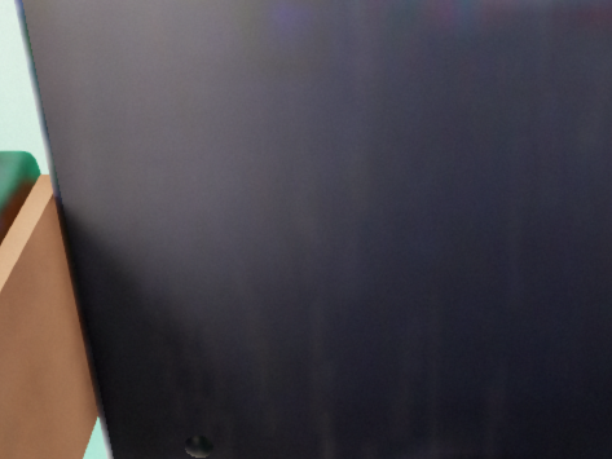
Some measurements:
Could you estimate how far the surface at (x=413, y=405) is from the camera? 86 millimetres or so.
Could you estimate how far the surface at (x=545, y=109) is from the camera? 70 millimetres or so.
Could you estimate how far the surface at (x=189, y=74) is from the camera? 73 millimetres or so.
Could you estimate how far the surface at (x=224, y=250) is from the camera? 80 millimetres or so.
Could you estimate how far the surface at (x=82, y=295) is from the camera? 84 millimetres or so.
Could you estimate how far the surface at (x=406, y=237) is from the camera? 78 millimetres or so.
